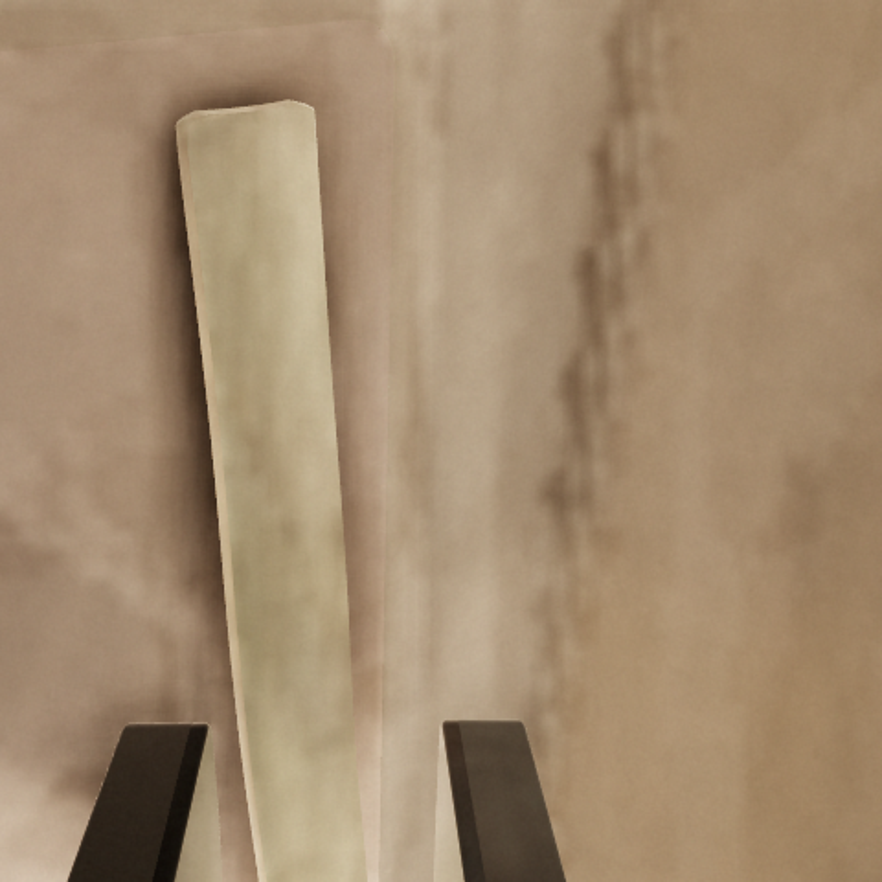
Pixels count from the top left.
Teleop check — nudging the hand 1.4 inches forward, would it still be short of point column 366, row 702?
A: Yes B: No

B: No

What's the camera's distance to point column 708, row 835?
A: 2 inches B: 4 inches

B: 4 inches

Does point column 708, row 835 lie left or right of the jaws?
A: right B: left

A: right

